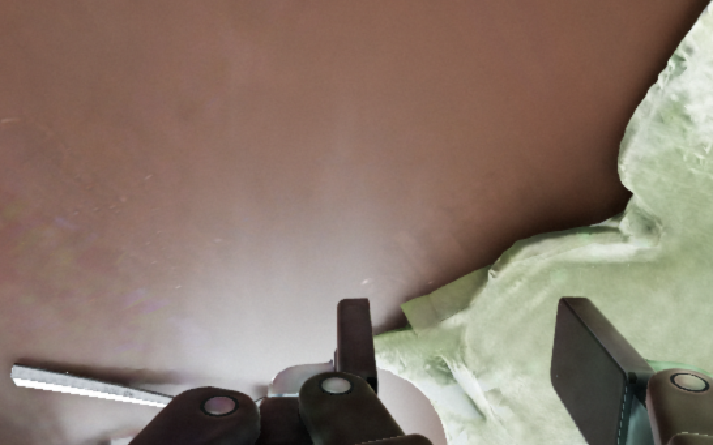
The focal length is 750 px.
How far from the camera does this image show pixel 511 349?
0.328 meters

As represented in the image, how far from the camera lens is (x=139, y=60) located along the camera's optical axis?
276mm

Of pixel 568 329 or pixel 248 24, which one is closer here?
pixel 568 329

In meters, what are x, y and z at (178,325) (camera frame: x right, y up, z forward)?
(-0.089, -0.051, 0.373)

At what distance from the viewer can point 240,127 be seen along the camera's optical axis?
296 mm

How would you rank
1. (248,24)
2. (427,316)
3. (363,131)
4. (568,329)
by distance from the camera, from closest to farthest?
(568,329) → (248,24) → (363,131) → (427,316)

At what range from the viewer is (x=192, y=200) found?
12.60 inches

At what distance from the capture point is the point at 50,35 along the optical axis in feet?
0.881

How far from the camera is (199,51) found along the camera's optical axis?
0.898ft

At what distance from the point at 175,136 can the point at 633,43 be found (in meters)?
0.176

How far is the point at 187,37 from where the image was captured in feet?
0.885

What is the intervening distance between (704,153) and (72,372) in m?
0.320

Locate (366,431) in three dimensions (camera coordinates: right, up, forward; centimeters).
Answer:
(0.1, -3.0, 10.8)

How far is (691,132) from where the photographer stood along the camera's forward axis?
0.915 feet

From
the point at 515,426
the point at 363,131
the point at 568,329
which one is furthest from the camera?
the point at 515,426

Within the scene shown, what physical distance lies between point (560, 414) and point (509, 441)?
0.086 ft

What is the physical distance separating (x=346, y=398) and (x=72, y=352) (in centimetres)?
30.9

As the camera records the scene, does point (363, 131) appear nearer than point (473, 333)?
Yes

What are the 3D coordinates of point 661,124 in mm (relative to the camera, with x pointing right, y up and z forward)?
(113, 36, 284)

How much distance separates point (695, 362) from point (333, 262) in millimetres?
156

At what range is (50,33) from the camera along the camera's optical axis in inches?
10.55

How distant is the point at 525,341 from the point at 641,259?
0.059 metres

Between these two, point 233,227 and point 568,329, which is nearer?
point 568,329
